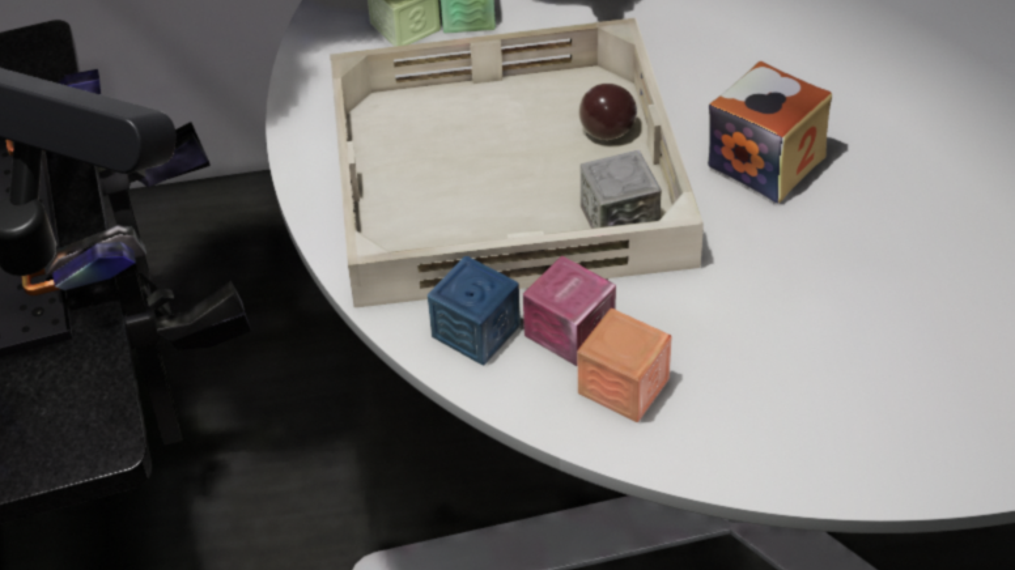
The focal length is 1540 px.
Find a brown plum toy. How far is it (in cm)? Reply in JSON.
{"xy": [614, 110], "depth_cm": 139.6}
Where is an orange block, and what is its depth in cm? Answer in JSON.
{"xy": [619, 345], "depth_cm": 119.0}
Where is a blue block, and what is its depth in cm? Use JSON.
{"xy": [483, 324], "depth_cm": 122.5}
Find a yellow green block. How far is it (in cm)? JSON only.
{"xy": [407, 11], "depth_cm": 154.2}
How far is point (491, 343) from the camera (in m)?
1.253
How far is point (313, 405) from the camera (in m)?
2.149
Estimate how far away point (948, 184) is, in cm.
135.1
